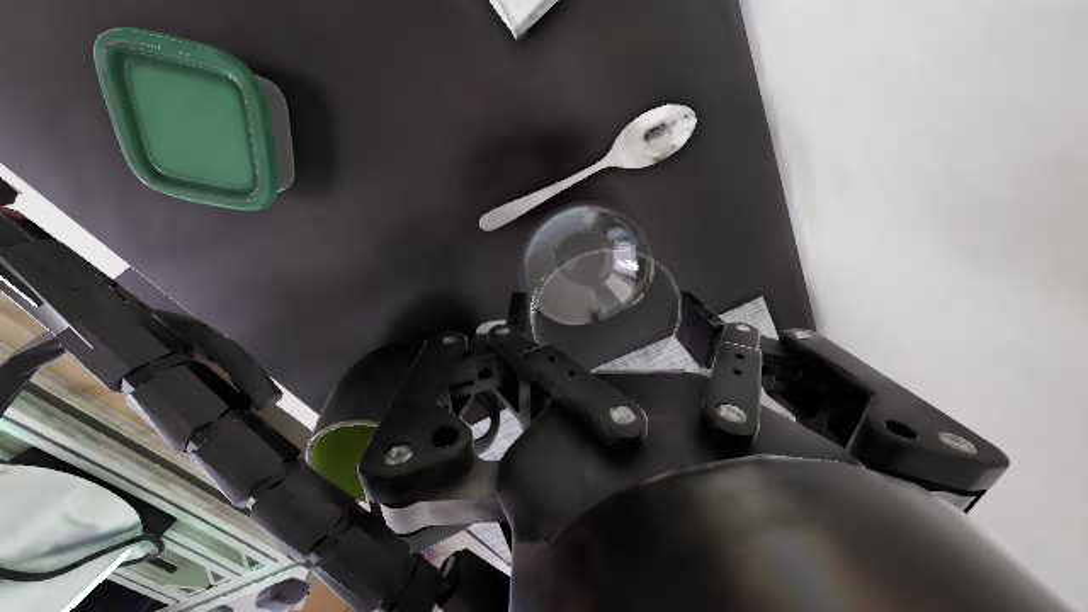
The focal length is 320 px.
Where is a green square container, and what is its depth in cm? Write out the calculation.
Location: (196, 99)
Endpoints: (173, 195), (210, 46)
Span in pixels = sqrt((210 - 173)^2 + (195 - 46)^2) = 154 px
Physical span ≈ 9.8 cm
Distance = focal length * physical span / span in pixels = 320 * 9.8 / 154 = 20.4 cm
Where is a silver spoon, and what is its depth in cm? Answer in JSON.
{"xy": [674, 128], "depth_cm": 22.9}
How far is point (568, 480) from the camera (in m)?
0.066
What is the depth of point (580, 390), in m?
0.082
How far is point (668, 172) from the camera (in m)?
0.250
